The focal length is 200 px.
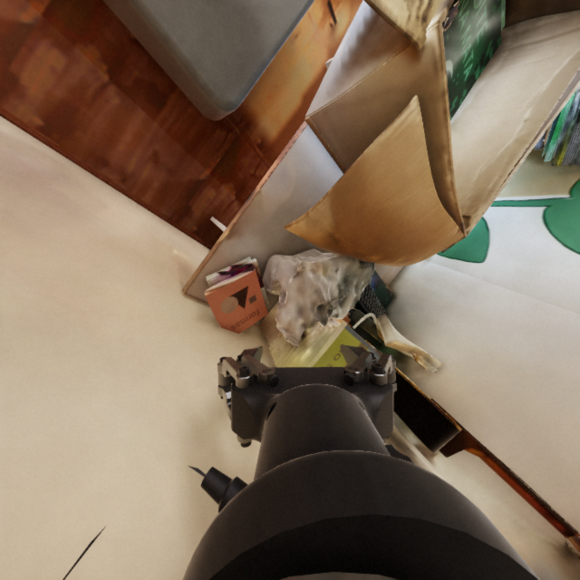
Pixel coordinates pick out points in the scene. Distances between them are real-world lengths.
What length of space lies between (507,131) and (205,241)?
1.043 m

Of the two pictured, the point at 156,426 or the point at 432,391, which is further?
the point at 432,391

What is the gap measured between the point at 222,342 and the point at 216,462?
6.63 inches

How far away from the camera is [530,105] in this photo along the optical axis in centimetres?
34.7

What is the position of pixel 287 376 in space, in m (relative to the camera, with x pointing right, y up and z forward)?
(-0.001, -0.054, 0.123)

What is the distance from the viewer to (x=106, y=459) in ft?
0.361

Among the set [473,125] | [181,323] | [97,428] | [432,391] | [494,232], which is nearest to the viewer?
[97,428]

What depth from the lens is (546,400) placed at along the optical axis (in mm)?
412

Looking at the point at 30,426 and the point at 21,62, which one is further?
the point at 21,62

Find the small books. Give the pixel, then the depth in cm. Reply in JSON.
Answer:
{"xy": [242, 309], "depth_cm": 34.3}

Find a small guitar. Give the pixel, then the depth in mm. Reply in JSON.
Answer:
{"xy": [425, 425], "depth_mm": 366}

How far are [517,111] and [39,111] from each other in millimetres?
1201

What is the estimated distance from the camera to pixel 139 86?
0.654 metres

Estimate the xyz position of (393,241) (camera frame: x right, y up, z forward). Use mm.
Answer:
(164, 77, 308)

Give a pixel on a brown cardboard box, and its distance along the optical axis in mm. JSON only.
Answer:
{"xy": [375, 210], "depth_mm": 261}

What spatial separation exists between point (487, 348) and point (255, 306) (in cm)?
59.3

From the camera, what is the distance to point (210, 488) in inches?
2.39

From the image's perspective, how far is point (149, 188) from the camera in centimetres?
78.8

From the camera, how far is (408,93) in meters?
0.193

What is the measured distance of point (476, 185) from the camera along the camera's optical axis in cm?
36.9
